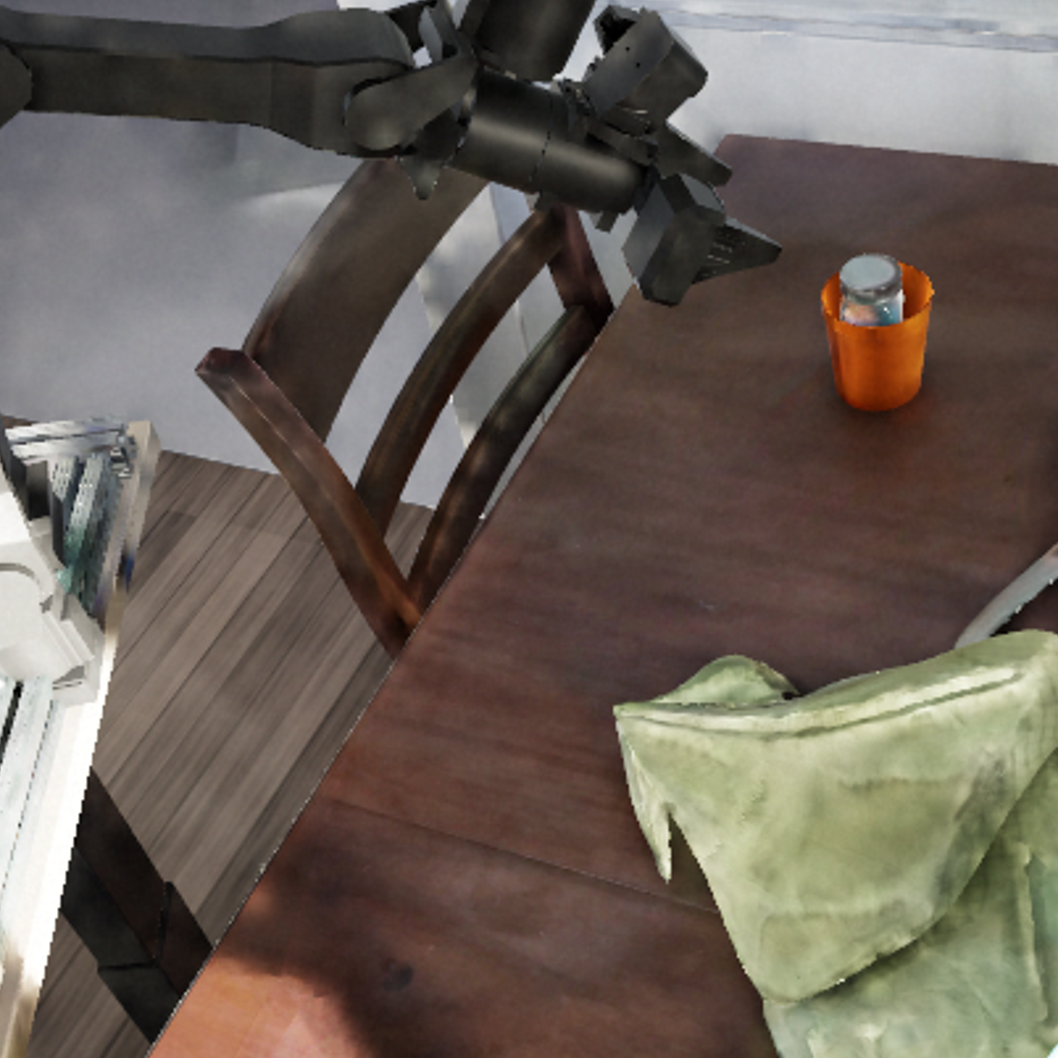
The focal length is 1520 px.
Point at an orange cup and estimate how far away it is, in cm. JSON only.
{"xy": [859, 369], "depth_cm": 108.3}
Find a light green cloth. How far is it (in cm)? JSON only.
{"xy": [982, 856], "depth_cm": 81.4}
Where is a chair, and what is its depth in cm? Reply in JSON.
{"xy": [327, 330], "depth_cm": 103.5}
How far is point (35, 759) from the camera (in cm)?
97.7
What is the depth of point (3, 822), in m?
0.929
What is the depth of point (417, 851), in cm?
92.7
